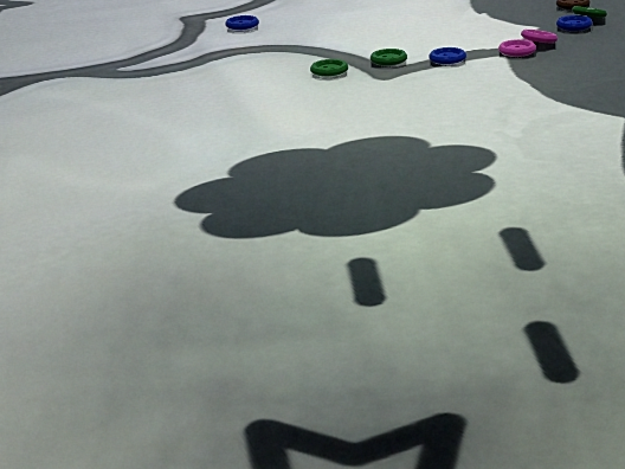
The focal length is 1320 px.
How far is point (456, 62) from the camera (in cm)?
39.1
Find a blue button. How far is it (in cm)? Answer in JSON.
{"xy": [436, 55], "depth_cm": 39.3}
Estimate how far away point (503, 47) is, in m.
0.397
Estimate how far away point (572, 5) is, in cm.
43.8
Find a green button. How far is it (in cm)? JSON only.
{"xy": [381, 58], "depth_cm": 39.3}
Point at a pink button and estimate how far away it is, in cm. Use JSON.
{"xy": [503, 47], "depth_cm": 39.7}
